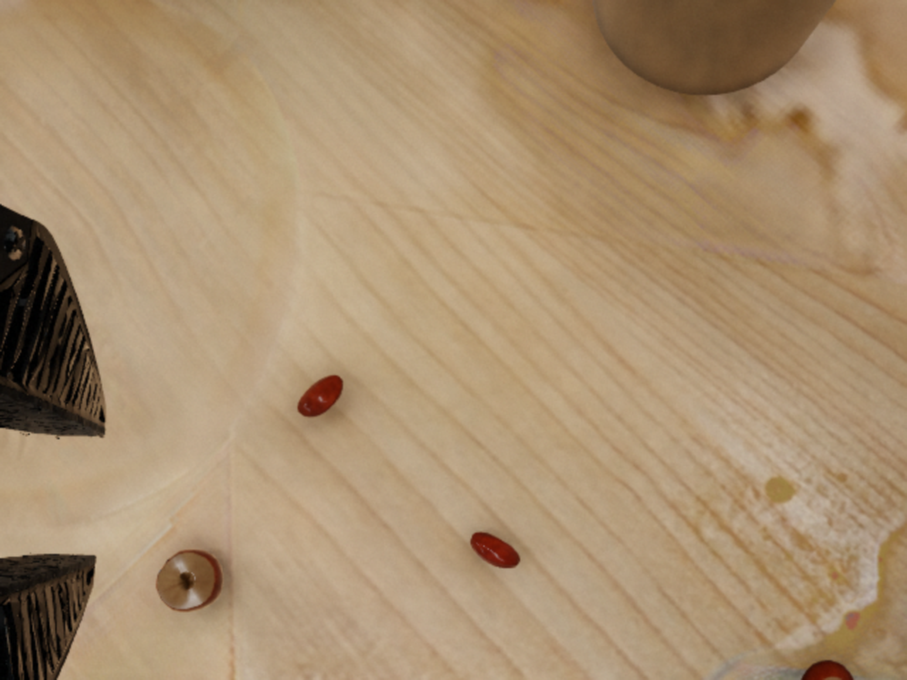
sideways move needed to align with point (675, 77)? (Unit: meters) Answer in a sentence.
The left/right gap between the gripper fingers and point (675, 77) measures 0.116 m right.
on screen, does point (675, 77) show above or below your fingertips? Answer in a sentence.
Point (675, 77) appears above the fingertips in the picture.
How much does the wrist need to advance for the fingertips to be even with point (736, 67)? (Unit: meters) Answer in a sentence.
Projected onto the approach axis, the distance from the fingertips to point (736, 67) comes to 0.030 m.
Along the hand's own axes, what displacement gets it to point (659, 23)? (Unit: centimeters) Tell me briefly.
Move 11.1 cm right, 9.3 cm up and 1.2 cm forward.
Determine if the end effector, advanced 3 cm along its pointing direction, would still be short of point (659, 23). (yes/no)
No.
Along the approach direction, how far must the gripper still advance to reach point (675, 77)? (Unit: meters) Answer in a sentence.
Depth-wise, along the approach, point (675, 77) lies in front of the fingers by 0.039 m.
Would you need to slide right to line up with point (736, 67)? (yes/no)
Yes.
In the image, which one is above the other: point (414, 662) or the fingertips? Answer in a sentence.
The fingertips appear above point (414, 662) in the image.
